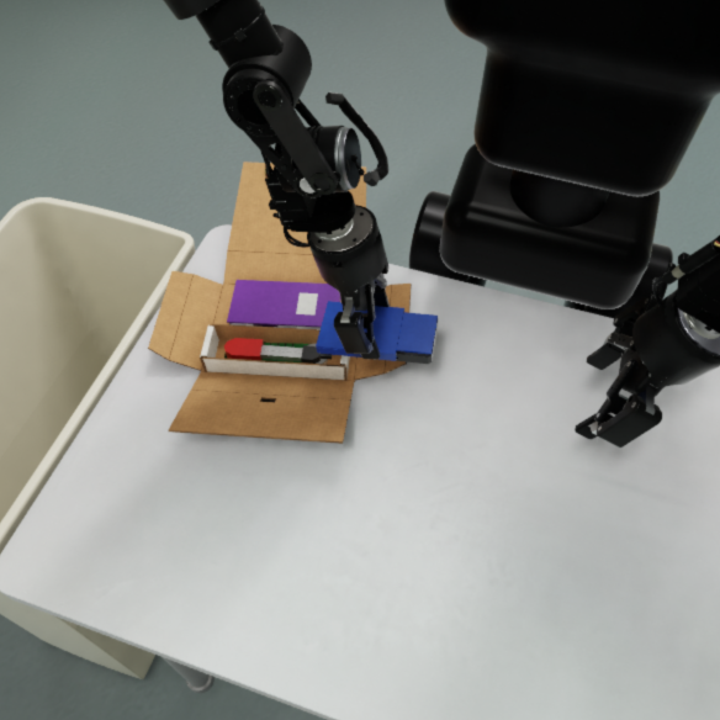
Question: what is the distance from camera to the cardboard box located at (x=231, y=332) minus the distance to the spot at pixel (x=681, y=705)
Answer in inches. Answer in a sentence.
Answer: The cardboard box located at (x=231, y=332) is more remote from the camera than the spot at pixel (x=681, y=705) by 10.0 inches.

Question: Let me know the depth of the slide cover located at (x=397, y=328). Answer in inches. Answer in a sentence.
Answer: The slide cover located at (x=397, y=328) has a depth from the camera of 34.4 inches.

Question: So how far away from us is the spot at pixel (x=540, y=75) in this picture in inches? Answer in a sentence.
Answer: From the viewpoint of this photo, the spot at pixel (x=540, y=75) is 28.5 inches away.

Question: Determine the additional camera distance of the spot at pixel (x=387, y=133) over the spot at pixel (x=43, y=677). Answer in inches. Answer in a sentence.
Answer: Along the depth axis, the spot at pixel (x=387, y=133) lies beyond the spot at pixel (x=43, y=677) by 37.8 inches.

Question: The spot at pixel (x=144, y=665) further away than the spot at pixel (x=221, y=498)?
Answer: Yes.

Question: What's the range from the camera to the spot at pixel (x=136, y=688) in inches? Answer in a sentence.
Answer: From the viewpoint of this photo, the spot at pixel (x=136, y=688) is 56.4 inches away.

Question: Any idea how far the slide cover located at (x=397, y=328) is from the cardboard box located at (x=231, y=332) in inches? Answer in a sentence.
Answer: The real-world distance between the slide cover located at (x=397, y=328) and the cardboard box located at (x=231, y=332) is approximately 9.4 inches.

